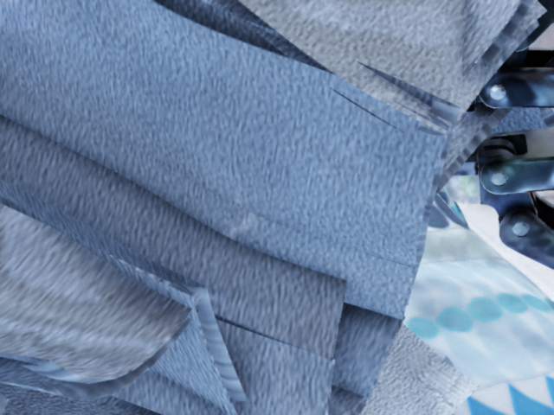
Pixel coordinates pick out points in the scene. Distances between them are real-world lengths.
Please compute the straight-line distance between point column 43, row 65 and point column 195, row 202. They're about 6.4 centimetres apart.
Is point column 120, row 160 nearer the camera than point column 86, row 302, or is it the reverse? That's point column 86, row 302.
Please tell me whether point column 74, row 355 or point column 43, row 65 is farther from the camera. That's point column 43, row 65.
